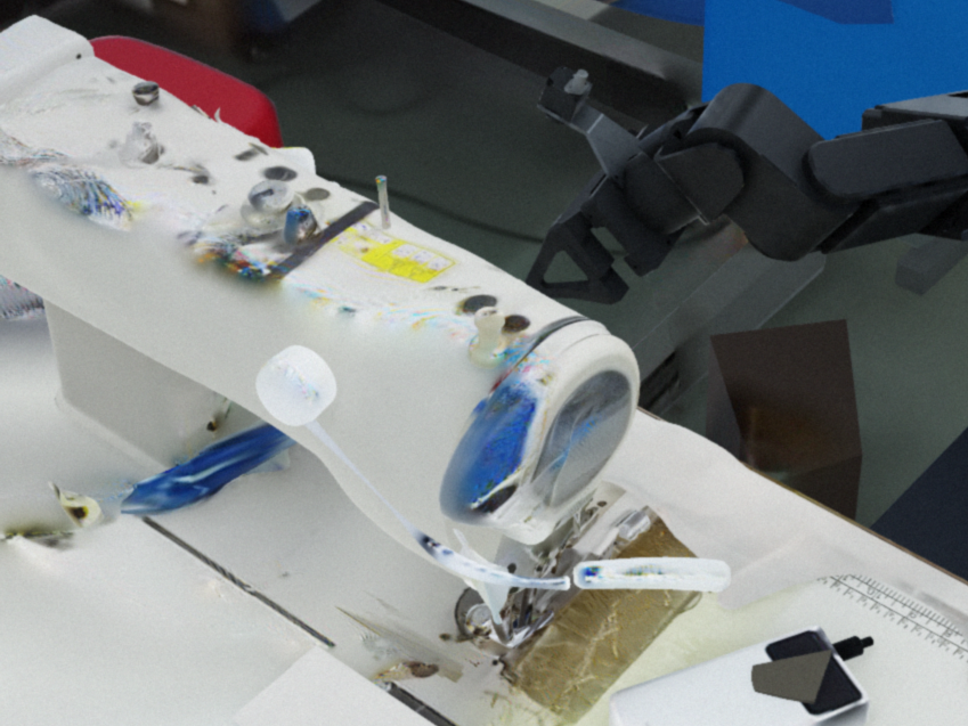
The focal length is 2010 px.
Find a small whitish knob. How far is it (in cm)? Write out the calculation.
Pixel: (482, 345)
Opposite edges: (484, 369), (497, 307)
Size in the image = sqrt((497 - 484)^2 + (369 - 307)^2) = 63 px
Actual size ≈ 3.4 cm
Distance from the camera = focal length * actual size / size in the image = 2010 * 3.4 / 63 = 108.5 cm
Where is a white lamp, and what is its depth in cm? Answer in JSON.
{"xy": [297, 398], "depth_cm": 111.0}
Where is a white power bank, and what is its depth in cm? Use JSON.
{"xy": [692, 701], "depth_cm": 118.2}
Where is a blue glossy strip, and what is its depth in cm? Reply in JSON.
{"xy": [153, 491], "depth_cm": 134.1}
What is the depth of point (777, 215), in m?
1.28
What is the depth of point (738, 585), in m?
1.29
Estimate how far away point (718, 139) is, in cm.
126.5
